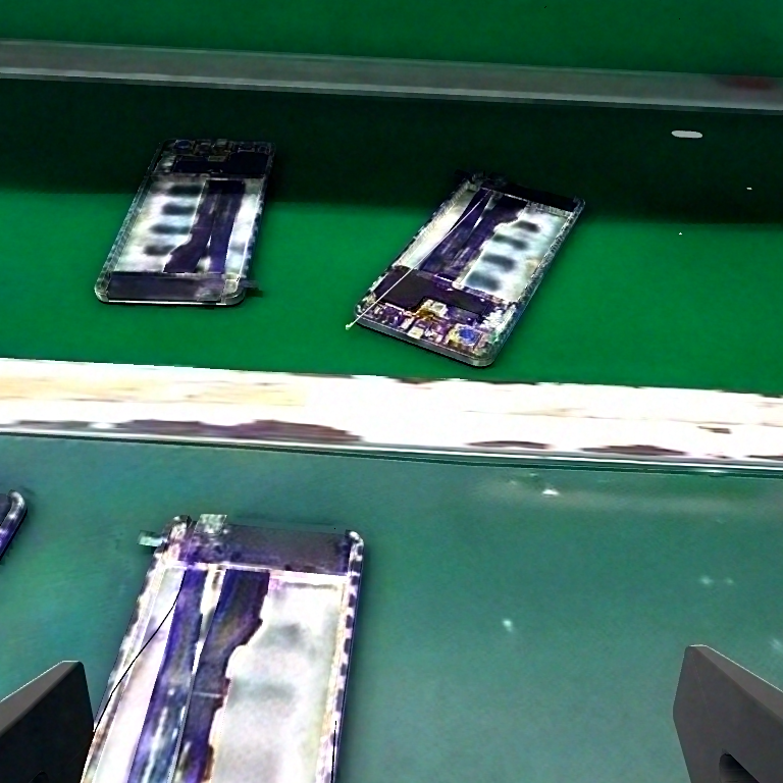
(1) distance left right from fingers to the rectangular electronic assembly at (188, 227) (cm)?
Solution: Left: 11.0 centimeters
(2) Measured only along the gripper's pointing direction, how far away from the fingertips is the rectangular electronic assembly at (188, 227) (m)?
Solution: 0.335 meters
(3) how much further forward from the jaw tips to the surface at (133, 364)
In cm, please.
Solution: 23.9 centimeters
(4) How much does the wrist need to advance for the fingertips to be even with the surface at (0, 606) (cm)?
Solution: 12.4 centimeters
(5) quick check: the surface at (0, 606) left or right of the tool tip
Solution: Left
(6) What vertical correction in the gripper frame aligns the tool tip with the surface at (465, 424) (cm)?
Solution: Down: 5.2 centimeters
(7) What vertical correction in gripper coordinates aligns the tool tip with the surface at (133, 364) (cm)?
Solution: Down: 3.6 centimeters
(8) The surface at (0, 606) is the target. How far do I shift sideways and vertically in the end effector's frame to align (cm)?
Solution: Left: 13.5 centimeters, down: 8.4 centimeters
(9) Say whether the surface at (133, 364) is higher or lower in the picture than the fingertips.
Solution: Higher
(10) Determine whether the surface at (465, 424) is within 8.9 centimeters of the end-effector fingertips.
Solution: No
